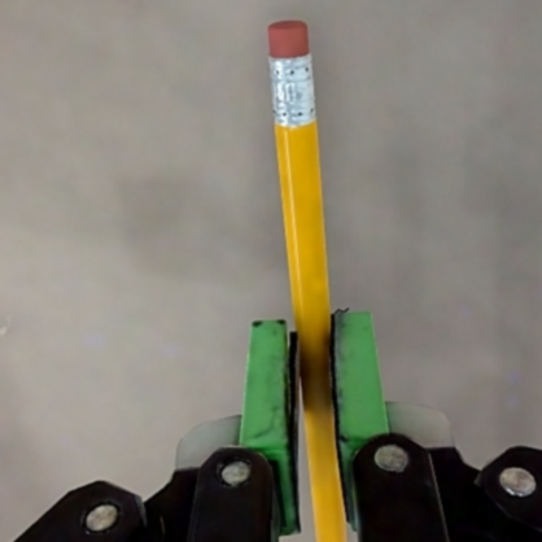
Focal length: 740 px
Input: Please tell me the depth of the point at (101, 71) as seen from the camera. Report lengths in m. No need to be exact. Digits only.
Output: 0.18
Input: I want to know how far the pencil at (328, 523) is from the point at (384, 390). Report lengths in m. No need to be exact. Digits only.
Output: 0.05
Input: Distance of the pencil at (328, 523) from the lens in m? No need to be exact. Digits only.
Output: 0.18
Input: Determine the distance from the point at (202, 385) to the point at (101, 71). Report lengths in m. No need to be exact. Digits only.
Output: 0.10
Input: For the log: distance between the point at (519, 196) and the point at (12, 165) in m? No need to be exact. Digits only.
Output: 0.13
